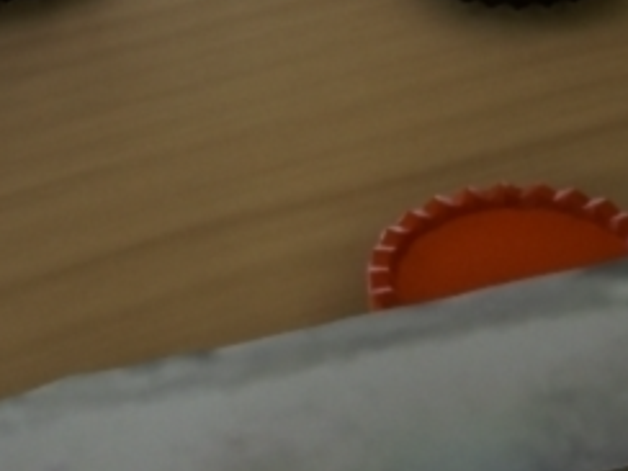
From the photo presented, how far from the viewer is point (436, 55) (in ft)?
0.735

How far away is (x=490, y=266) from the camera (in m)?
0.174

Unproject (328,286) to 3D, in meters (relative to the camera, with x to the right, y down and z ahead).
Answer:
(0.002, 0.006, 0.182)

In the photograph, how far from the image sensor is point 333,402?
5.30 inches

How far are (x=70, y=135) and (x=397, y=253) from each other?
0.191 feet

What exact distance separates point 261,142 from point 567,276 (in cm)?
7.4

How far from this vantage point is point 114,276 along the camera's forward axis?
0.186 metres

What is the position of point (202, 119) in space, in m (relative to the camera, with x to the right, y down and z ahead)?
(-0.015, -0.016, 0.214)

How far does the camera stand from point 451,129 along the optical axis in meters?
0.207

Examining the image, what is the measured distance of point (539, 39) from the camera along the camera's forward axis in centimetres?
22.5

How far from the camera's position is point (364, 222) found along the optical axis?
0.192 meters

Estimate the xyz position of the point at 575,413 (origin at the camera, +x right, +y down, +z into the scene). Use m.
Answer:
(0.022, 0.015, 0.134)

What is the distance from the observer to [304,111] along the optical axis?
214mm

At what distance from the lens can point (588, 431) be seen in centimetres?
13.3
